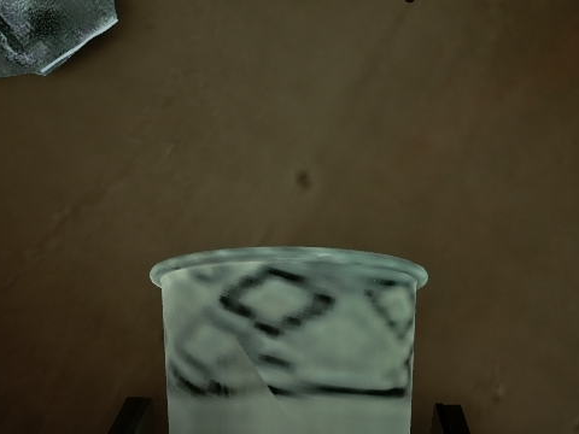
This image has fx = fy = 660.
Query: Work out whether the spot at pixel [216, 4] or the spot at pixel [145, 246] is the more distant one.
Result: That would be the spot at pixel [216, 4].
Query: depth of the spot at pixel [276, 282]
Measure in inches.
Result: Approximately 5.5 in.
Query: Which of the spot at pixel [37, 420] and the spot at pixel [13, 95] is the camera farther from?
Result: The spot at pixel [13, 95] is farther.
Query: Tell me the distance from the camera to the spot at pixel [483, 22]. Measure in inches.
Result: Close to 9.9 in.
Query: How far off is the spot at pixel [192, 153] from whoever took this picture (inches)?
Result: I'd estimate 9.3 in.
